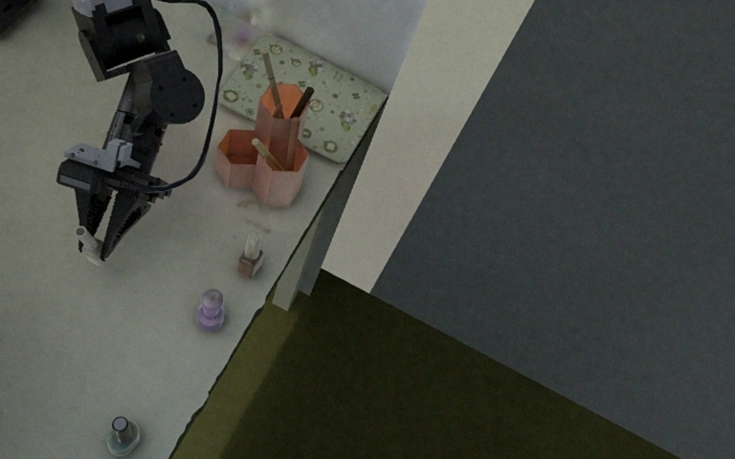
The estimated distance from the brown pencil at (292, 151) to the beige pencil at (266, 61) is 4.4 inches.
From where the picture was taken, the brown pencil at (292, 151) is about 36.4 inches away.
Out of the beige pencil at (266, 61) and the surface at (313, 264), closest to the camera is the beige pencil at (266, 61).
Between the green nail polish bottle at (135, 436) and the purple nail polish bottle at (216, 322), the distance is 6.0 inches.
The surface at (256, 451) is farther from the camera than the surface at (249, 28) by 17.1 inches.
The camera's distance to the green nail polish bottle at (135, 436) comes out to 30.6 inches.
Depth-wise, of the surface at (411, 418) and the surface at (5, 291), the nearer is the surface at (5, 291).
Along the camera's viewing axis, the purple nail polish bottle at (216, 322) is 34.0 inches out.
